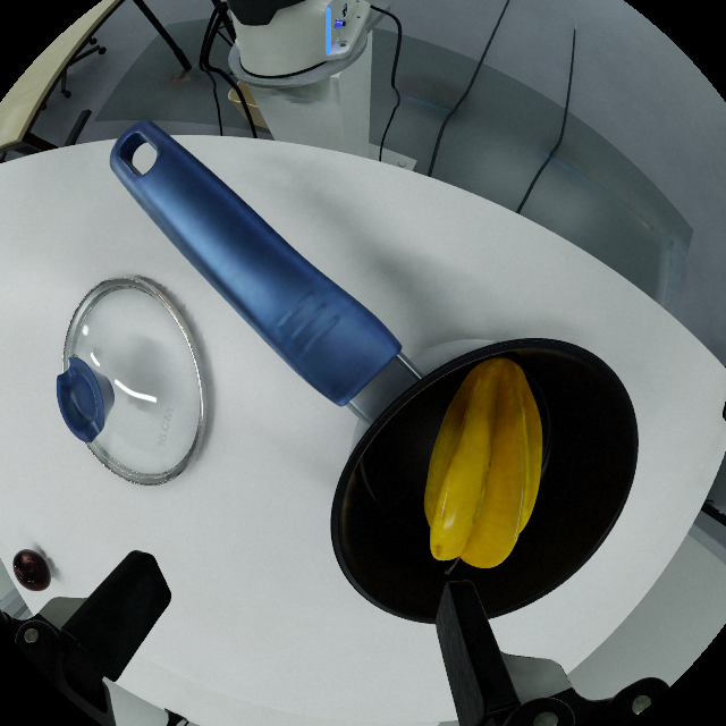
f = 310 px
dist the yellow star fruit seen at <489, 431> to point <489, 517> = 4.9 cm
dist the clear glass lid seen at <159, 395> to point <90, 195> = 21.4 cm
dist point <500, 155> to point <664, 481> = 111.0 cm
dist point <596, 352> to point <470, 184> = 92.8 cm
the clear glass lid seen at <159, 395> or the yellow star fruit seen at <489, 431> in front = The yellow star fruit
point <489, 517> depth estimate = 14.4 cm
